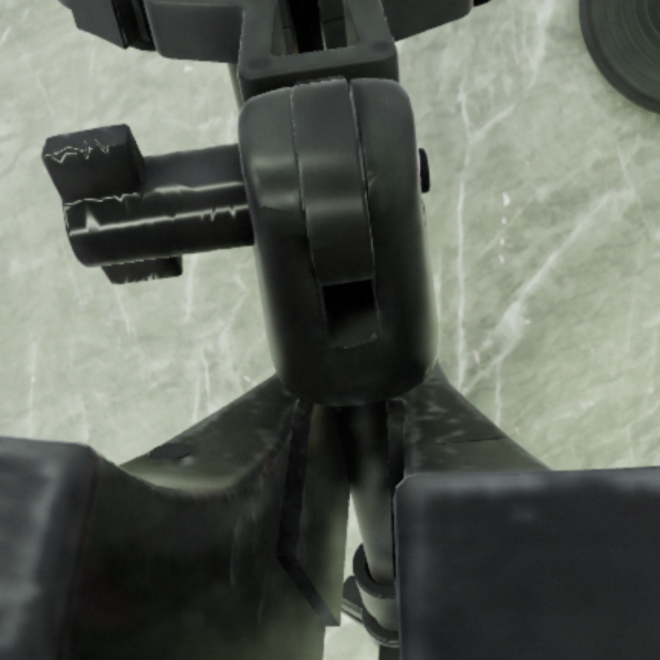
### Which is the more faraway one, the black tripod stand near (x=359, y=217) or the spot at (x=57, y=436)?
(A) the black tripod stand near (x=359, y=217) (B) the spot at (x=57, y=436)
B

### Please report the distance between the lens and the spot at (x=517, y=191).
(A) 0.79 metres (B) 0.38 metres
B

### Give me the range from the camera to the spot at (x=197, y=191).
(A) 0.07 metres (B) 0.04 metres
A

